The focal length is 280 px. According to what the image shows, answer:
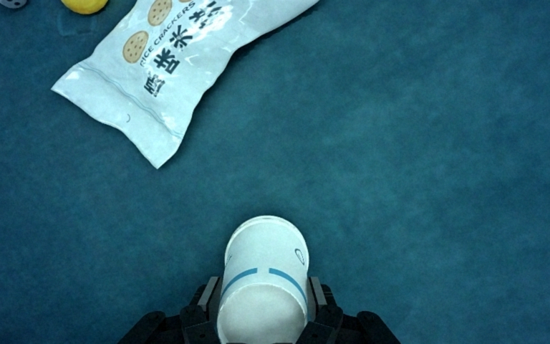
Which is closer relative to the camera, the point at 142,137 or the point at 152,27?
the point at 152,27

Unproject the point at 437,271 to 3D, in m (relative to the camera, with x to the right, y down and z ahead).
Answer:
(0.158, 0.097, 0.272)

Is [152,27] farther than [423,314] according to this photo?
No

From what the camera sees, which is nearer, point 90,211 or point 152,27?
point 152,27

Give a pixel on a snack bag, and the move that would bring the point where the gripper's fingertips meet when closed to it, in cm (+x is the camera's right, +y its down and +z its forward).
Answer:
[135, 70], offset (-10.8, -16.7, 3.5)

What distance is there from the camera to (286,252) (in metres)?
0.197

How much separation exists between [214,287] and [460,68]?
277mm

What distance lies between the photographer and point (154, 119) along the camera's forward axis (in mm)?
248

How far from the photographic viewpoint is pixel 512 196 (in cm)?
26.5

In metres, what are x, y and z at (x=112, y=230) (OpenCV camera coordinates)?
(-0.157, 0.056, 0.270)

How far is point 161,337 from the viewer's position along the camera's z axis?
0.143 m

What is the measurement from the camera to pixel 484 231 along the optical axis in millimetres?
268

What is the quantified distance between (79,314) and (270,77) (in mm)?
298

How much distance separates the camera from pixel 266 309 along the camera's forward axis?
164 millimetres

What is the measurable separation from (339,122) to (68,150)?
0.255 meters

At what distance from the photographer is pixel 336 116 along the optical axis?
0.850ft

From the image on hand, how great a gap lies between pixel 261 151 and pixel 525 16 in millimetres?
265

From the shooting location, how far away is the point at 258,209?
0.268 metres
